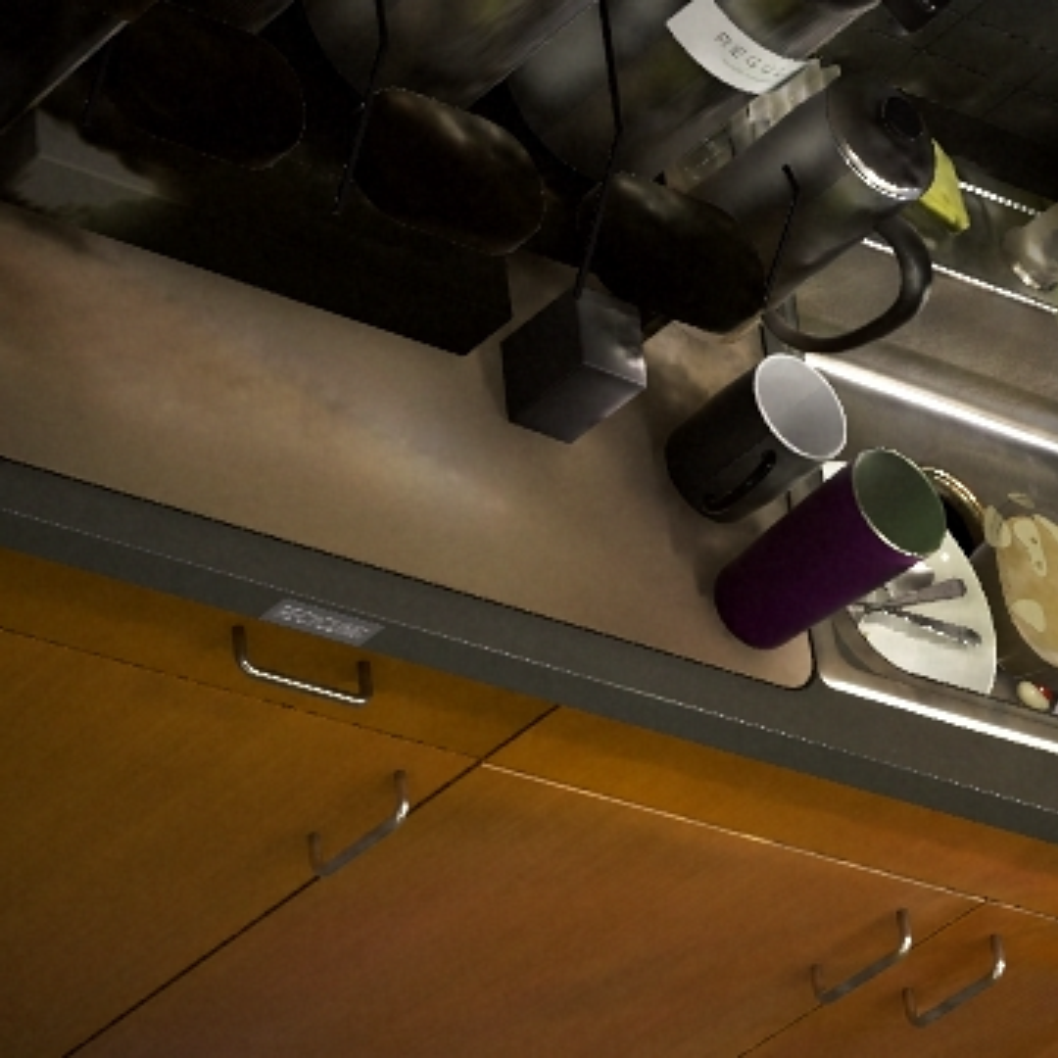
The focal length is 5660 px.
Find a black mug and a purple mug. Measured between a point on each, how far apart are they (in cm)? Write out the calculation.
Black mug: pixel (739, 468), depth ≈ 379.5 cm
Purple mug: pixel (853, 559), depth ≈ 371.5 cm
Difference across the image ≈ 9.9 cm
Depth difference = 379.5 - 371.5 = 8.0 cm
Total distance = √(difference across the image² + depth difference²) = √(9.9² + 8.0²) = 12.7 cm
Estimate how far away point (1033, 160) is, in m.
4.310
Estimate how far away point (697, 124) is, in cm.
379.0
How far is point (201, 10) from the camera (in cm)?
356.8
